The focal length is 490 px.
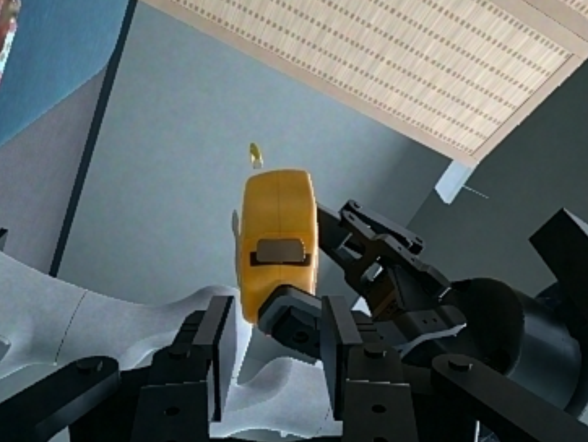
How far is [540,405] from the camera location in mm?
93

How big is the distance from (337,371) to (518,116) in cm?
141.9

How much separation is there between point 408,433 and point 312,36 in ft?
4.289

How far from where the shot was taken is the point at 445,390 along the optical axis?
0.338 ft

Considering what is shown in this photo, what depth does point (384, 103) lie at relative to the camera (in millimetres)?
1393

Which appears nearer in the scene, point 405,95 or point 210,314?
point 210,314

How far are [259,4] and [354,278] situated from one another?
1.131m

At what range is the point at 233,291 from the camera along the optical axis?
738 millimetres

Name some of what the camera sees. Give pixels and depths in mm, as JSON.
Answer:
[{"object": "yellow tape measure", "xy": [276, 215], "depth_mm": 186}]

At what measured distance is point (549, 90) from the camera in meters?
1.295

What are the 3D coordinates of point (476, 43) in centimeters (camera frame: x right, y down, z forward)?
(45.4, -43.9, 123.7)

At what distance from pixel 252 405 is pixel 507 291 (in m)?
0.529

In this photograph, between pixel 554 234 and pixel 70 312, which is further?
pixel 70 312

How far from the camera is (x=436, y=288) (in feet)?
0.819

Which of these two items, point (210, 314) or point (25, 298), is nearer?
point (210, 314)

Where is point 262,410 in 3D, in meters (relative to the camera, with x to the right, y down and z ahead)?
(-0.046, 0.275, 0.698)

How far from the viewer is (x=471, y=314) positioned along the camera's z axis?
0.256m

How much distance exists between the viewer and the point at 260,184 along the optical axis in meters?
0.223
